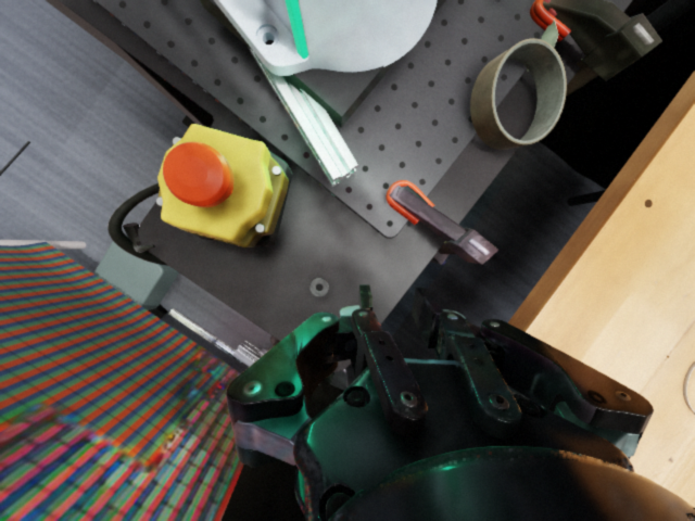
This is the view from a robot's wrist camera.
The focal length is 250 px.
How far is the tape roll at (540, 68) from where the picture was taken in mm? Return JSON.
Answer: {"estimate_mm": 237}
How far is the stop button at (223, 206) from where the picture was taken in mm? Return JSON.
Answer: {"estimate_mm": 189}
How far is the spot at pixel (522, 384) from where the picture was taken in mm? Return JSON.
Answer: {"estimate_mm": 106}
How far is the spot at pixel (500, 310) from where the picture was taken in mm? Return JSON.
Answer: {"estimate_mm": 1153}
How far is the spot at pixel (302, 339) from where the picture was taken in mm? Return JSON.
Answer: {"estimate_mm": 106}
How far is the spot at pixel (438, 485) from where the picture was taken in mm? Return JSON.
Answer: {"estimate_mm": 38}
